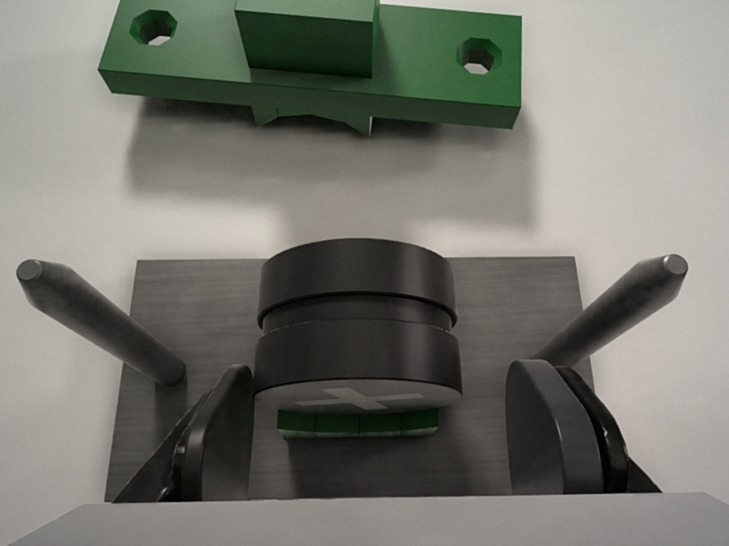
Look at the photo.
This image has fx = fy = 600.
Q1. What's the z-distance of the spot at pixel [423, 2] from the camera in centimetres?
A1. 23.7

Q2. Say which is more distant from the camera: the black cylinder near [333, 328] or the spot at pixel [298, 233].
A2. spot at pixel [298, 233]

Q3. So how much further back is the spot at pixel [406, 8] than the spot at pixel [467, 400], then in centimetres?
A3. 3.3

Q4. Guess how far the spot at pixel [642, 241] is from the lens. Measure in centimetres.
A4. 19.9

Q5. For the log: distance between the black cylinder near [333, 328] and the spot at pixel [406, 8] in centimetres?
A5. 13.3

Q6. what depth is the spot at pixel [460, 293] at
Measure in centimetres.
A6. 18.2

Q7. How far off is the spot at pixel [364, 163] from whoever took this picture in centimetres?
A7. 21.0

